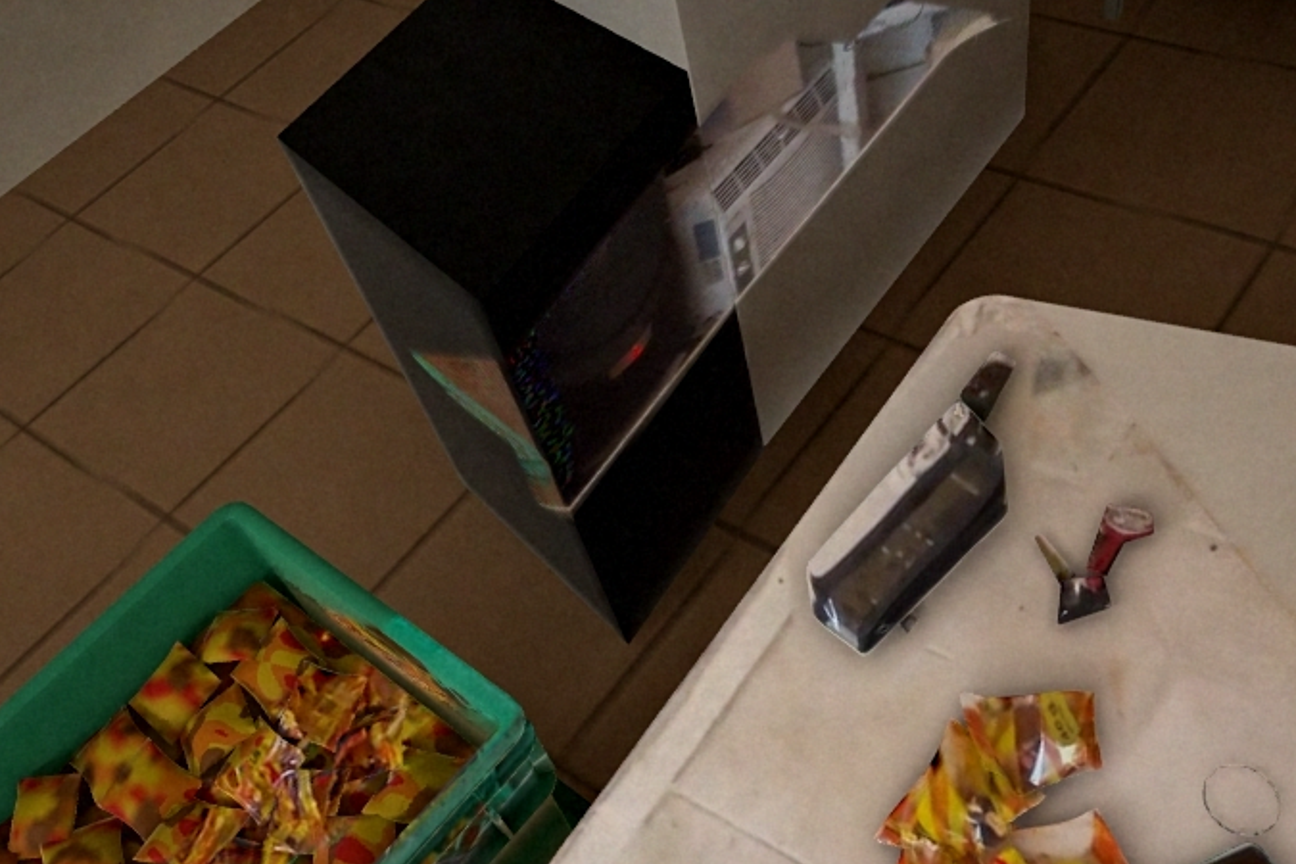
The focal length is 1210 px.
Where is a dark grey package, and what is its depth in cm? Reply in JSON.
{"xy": [868, 555], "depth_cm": 88.7}
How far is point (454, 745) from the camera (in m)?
1.01
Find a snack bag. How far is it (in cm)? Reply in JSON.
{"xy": [1060, 726], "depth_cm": 79.9}
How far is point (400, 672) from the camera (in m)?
1.09
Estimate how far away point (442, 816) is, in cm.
88.4
